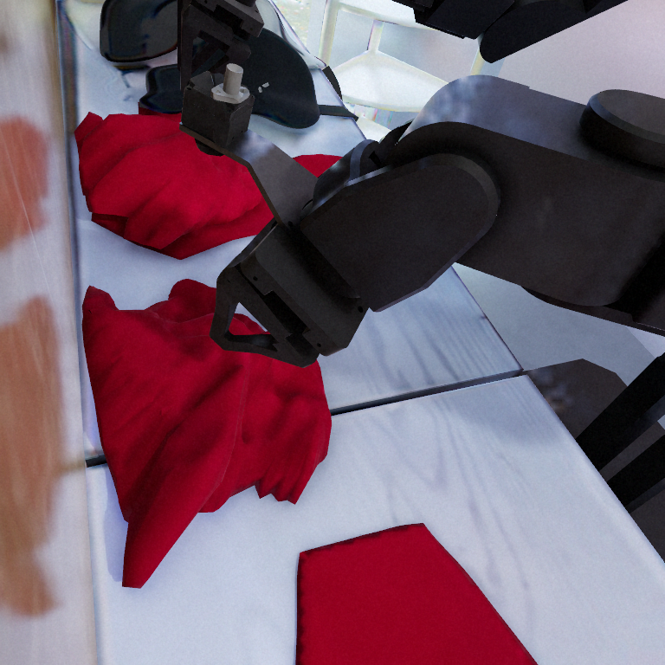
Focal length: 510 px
point (638, 430) observed depth (inches): 37.0
point (612, 226) depth estimate (inches): 7.3
est. distance point (627, 180) to the crumpled red cloth at (255, 432) (inches): 11.7
viewer distance to point (627, 180) (inches): 6.9
the crumpled red cloth at (255, 432) depth from viewpoint (inches): 15.4
camera-nearest of point (477, 636) and point (220, 28): point (477, 636)
sensor-to-point (299, 448) distance (inches): 14.9
